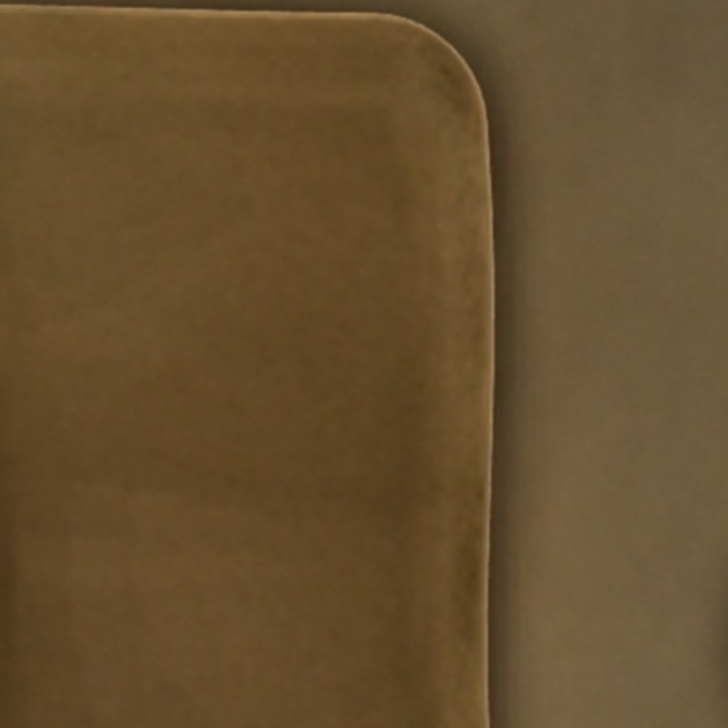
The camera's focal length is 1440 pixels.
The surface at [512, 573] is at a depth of fourteen centimetres.
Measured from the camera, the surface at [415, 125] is eleven centimetres away.
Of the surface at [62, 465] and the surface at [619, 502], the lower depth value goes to the surface at [62, 465].
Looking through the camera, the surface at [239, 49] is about eleven centimetres away.
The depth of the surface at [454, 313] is eleven centimetres.
